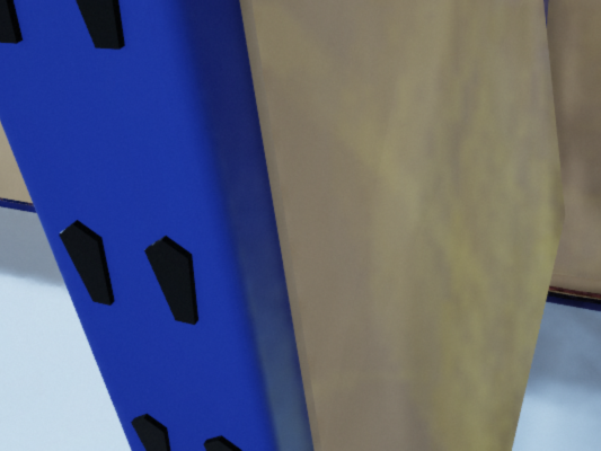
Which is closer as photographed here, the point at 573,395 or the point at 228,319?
the point at 228,319

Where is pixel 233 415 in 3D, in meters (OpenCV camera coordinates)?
(-0.013, 0.037, 0.138)

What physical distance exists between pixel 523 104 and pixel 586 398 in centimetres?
23.4

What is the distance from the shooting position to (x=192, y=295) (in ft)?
0.392

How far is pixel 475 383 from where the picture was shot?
29.8 centimetres

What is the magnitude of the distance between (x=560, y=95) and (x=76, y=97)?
459 millimetres

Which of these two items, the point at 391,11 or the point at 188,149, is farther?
the point at 391,11

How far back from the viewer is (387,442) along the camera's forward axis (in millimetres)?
203

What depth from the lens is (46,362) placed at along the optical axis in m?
0.594

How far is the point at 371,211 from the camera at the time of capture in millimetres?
174

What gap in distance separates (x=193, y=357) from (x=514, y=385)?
273 mm

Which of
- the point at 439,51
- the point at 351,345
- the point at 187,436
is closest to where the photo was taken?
the point at 187,436

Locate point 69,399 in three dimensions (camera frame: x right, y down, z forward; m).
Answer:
(-0.180, 0.136, 0.557)

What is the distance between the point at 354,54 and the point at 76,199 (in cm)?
6.4

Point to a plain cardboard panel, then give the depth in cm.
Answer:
(346, 135), 15.0 cm

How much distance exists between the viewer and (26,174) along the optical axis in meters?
0.120

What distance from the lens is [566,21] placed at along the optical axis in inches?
18.70

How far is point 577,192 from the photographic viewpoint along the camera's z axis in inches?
21.29
